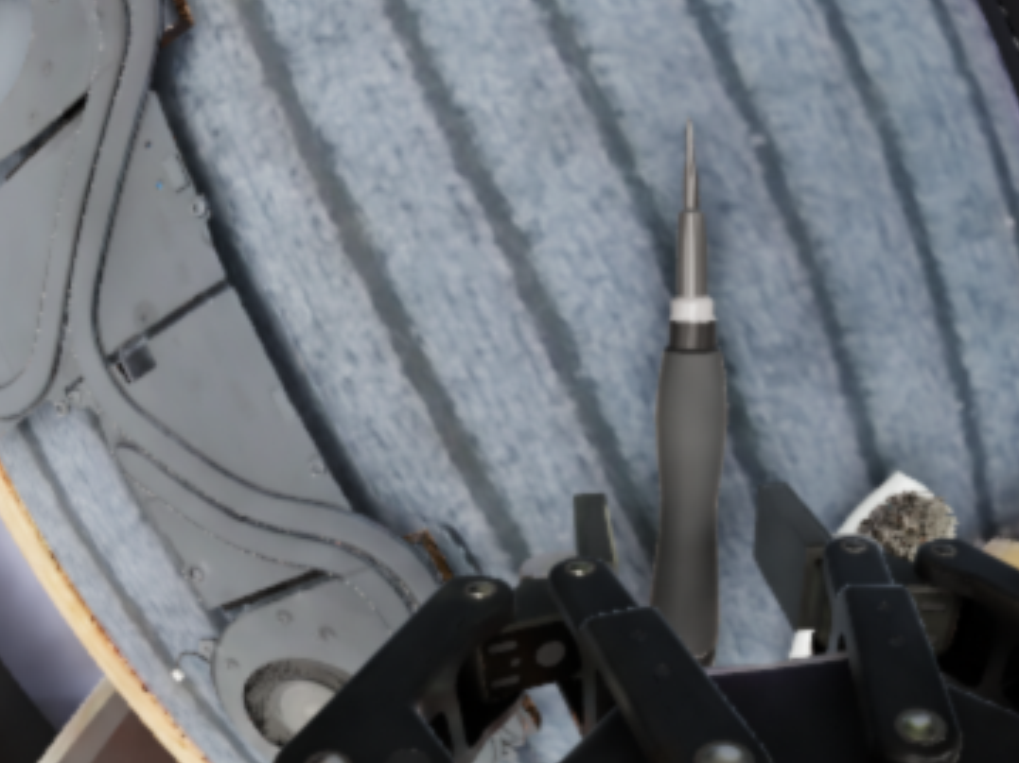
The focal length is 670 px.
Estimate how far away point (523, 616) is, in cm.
11.6
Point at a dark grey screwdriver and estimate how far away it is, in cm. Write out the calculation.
Pixel: (688, 565)
Opposite edges: (658, 390), (725, 392)
Size in pixels = √((725 - 658)² + (392 - 390)²) = 67 px
Actual size ≈ 1.7 cm
Depth = focal length × actual size / size in pixels = 670 × 1.7 / 67 = 17.0 cm
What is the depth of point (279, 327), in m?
0.170
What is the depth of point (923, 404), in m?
0.176
